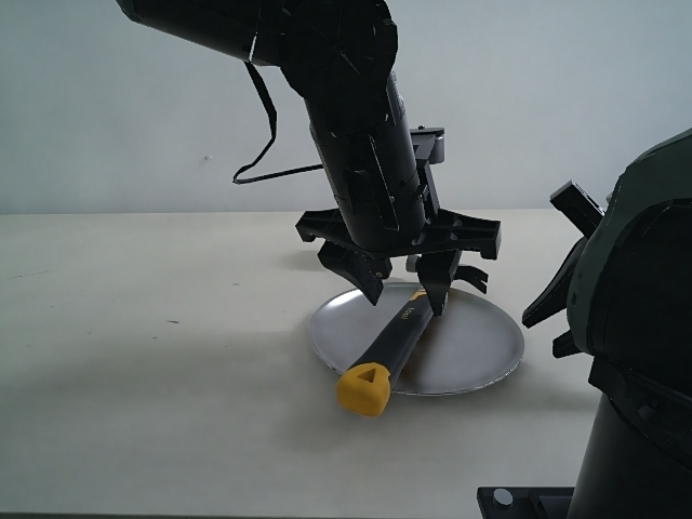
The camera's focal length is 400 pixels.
am i right that the spot at pixel (395, 200) is further from camera than the spot at pixel (30, 367) Answer: no
does the spot at pixel (49, 451) sit further than 10 cm away from the lens Answer: yes
Say the depth of the spot at pixel (261, 489). In cm, please. Leave out the unit. Answer: 23.9
Tell me the distance from the viewpoint to the spot at pixel (284, 3). In cm, please. Leave out the unit. Answer: 18.1
how about the spot at pixel (370, 340), is it farther than 93 cm from the camera Answer: no
